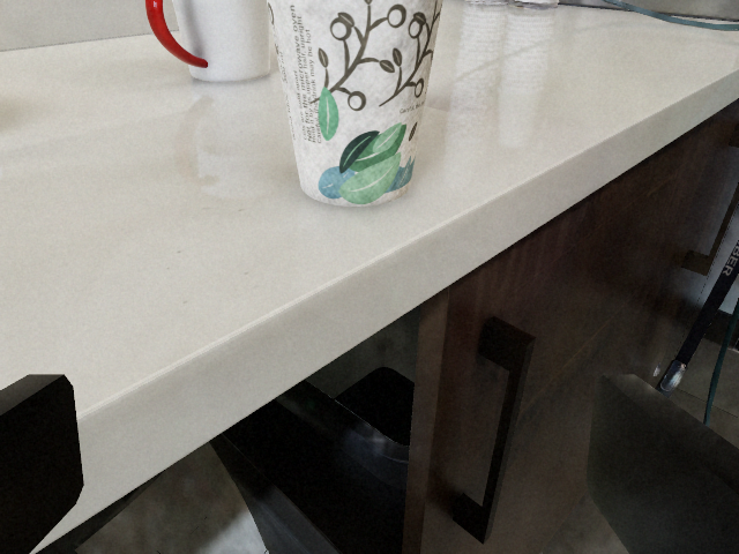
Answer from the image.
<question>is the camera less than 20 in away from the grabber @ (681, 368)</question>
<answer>no</answer>
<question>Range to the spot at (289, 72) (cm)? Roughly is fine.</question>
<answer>Depth: 24 cm.</answer>
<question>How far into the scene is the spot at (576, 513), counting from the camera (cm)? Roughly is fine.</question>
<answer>About 108 cm.</answer>
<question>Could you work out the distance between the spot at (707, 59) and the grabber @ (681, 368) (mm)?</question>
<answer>Around 604 mm.</answer>
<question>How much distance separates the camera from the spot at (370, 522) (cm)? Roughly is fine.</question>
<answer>Roughly 67 cm.</answer>
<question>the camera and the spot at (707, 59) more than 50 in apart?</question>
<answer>no</answer>
